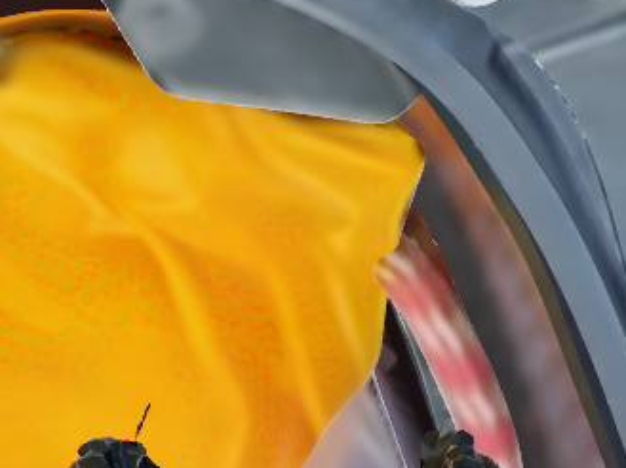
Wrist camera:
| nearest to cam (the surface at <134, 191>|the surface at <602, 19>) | The surface at <602, 19>. |
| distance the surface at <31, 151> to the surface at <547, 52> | 102 millimetres. |
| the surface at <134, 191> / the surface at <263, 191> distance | 22 millimetres. |
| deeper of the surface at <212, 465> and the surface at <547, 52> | The surface at <212, 465>. |
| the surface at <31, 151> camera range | 257 millimetres. |
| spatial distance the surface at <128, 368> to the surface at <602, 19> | 106 millimetres. |
